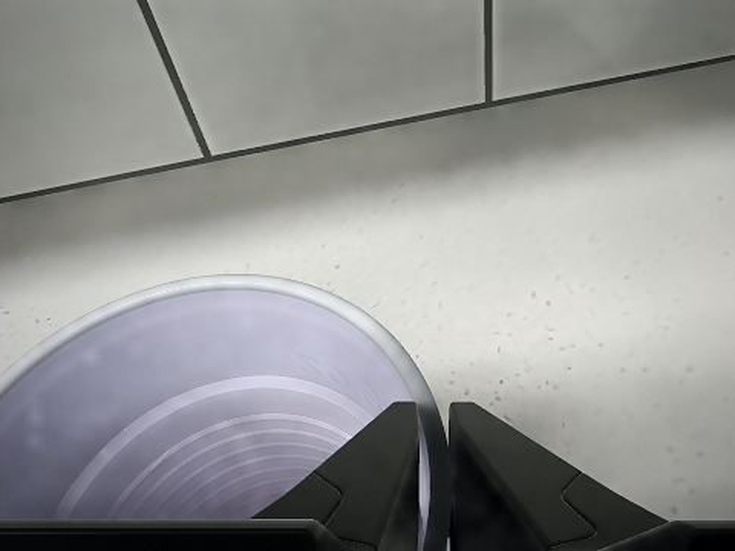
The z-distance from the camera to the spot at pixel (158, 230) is 417 millimeters.
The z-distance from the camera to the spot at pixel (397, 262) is 369 millimeters.
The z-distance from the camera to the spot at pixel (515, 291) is 342 millimeters.
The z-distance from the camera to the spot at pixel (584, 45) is 426 millimeters.
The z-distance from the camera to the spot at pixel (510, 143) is 425 millimeters.
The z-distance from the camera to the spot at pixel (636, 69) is 445 millimeters.
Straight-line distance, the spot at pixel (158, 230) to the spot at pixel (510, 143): 238 millimeters.
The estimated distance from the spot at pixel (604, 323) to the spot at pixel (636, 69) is 223 millimeters.
